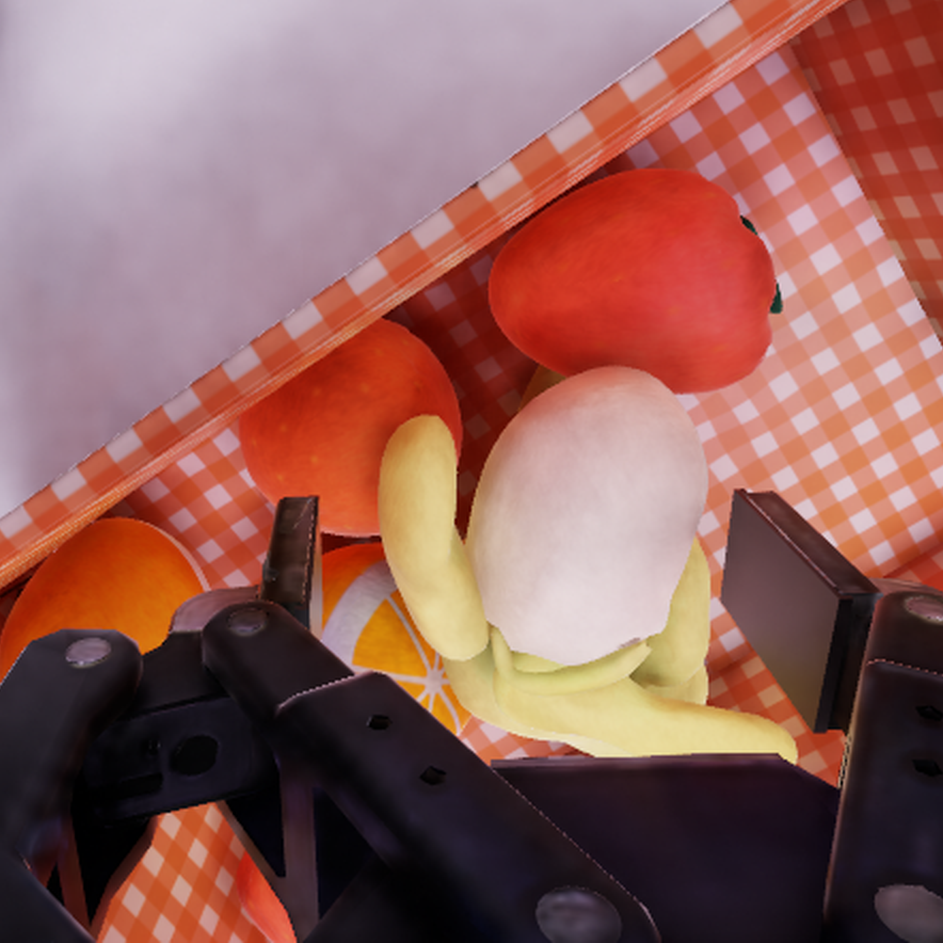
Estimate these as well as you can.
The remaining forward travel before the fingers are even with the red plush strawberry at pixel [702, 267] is 0.014 m.
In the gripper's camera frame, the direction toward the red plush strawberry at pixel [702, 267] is up.
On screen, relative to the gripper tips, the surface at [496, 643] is lower.
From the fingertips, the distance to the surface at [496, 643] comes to 0.030 m.
